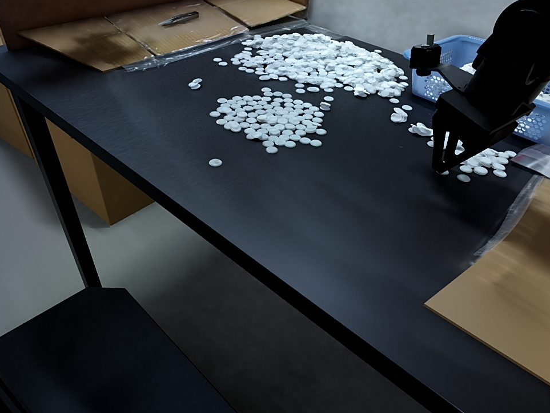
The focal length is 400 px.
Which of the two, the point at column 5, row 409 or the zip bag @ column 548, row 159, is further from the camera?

the zip bag @ column 548, row 159

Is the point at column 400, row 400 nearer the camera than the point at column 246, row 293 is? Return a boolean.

true

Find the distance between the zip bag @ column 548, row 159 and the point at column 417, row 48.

0.247 meters

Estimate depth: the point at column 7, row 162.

1.713 meters

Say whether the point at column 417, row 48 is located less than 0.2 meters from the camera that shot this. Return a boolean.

false

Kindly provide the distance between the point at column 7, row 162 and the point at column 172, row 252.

0.927 meters

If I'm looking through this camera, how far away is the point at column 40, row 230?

1.417 meters

